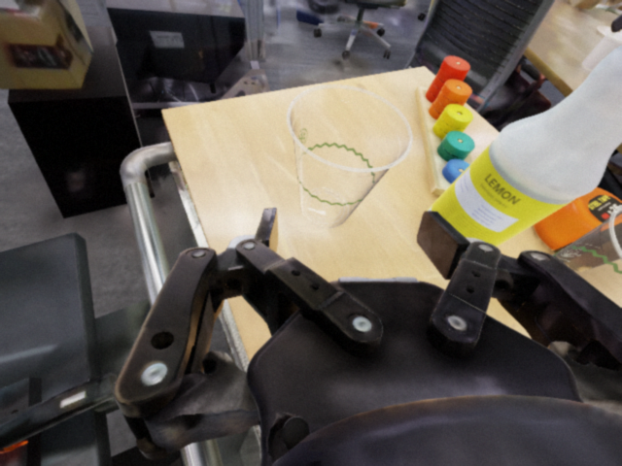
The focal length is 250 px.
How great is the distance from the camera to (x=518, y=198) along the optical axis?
6.91 inches

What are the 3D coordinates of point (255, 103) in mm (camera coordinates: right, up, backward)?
(-78, 180, -352)

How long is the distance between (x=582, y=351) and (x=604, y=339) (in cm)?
1.0

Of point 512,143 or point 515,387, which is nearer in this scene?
point 515,387

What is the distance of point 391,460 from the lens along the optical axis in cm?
3.0

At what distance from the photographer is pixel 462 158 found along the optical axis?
0.319m

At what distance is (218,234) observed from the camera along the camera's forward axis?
24.8 cm

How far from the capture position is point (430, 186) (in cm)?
31.7

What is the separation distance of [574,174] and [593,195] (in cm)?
18.8

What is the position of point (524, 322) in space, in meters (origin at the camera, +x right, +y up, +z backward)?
(0.087, -0.037, -0.103)

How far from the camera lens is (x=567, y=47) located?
1077 millimetres

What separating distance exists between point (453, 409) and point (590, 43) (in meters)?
1.868

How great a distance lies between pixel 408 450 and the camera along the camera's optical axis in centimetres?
3.0

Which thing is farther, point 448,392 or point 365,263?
point 365,263

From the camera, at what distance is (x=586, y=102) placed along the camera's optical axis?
14.0 centimetres

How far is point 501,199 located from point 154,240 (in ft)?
1.026

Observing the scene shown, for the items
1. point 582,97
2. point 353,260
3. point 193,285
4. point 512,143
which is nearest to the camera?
point 193,285
